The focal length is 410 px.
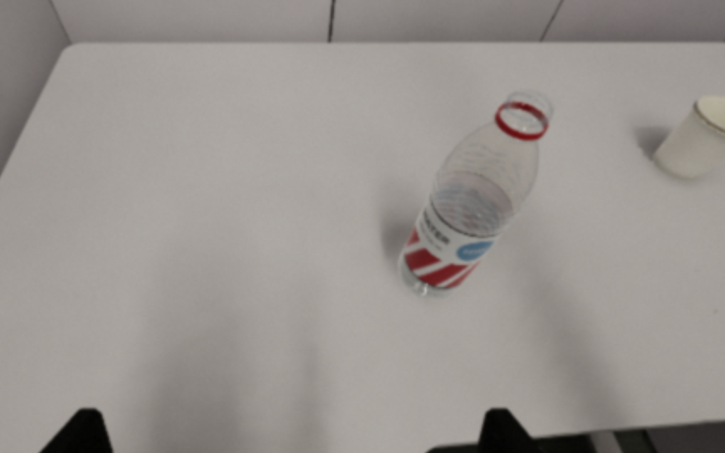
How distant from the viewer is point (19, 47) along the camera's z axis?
457mm

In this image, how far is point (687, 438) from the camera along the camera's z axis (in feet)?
3.405

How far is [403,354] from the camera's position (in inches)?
15.28

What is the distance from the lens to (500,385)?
39.0cm

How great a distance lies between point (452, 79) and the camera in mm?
637

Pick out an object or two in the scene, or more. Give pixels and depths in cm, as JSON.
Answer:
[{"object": "clear water bottle", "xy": [502, 165], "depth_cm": 26.8}, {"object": "white paper cup", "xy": [683, 156], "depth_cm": 55.3}]

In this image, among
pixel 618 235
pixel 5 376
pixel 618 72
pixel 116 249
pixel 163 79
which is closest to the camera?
pixel 5 376

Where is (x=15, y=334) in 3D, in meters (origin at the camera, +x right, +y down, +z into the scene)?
(-0.310, 0.097, 0.332)

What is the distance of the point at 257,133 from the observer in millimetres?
512

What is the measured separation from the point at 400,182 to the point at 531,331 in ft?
0.681

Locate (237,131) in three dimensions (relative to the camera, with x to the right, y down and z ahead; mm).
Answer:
(-166, -125, 509)

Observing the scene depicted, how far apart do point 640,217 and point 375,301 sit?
0.345 m

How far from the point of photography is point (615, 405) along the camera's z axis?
1.308 feet

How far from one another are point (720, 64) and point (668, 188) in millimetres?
374

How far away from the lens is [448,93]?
2.022 ft

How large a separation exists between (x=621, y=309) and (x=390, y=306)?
0.769ft

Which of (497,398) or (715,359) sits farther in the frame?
(715,359)

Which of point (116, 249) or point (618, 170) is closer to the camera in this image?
point (116, 249)
